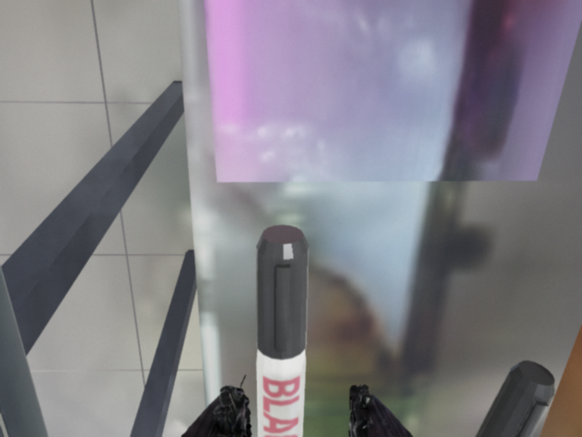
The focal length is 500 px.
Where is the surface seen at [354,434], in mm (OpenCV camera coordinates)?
(11, 38, 88)

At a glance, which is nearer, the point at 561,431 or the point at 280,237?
the point at 280,237

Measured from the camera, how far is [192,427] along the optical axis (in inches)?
2.99

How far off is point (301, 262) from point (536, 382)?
59 mm

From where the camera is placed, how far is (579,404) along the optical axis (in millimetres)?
111

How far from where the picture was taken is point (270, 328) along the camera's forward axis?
0.096 meters

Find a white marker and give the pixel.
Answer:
(283, 395)

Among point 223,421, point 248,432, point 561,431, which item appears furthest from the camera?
point 561,431

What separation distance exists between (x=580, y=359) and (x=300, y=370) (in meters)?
0.062

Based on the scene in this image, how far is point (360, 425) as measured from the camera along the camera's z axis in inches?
3.27

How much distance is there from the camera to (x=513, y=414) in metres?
0.110

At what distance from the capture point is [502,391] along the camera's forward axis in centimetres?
11.3

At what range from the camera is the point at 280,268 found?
0.088m

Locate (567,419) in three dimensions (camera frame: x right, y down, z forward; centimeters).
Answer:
(6.3, 4.6, 11.5)

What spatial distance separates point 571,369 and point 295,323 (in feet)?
0.218

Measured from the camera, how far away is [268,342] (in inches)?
3.85
